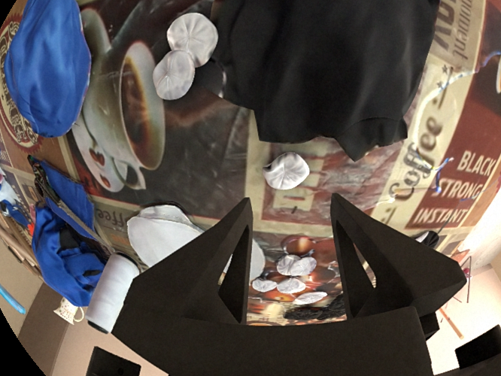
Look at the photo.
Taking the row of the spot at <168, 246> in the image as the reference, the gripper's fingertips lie above it.
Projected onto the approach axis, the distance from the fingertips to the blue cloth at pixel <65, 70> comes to 3.2 cm.
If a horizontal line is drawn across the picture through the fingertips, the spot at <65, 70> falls above it.
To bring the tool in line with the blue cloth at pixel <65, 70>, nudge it left.
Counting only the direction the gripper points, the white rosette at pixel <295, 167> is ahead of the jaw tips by 2.8 cm.
